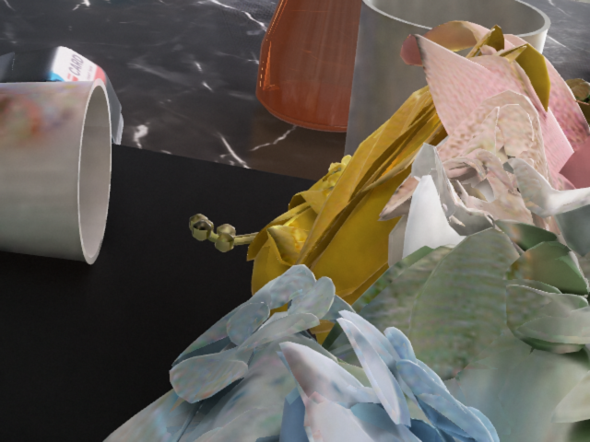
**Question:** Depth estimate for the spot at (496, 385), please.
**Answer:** Around 25.3 cm

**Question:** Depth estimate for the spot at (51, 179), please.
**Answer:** Around 43.7 cm

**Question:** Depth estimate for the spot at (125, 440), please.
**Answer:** Around 23.3 cm

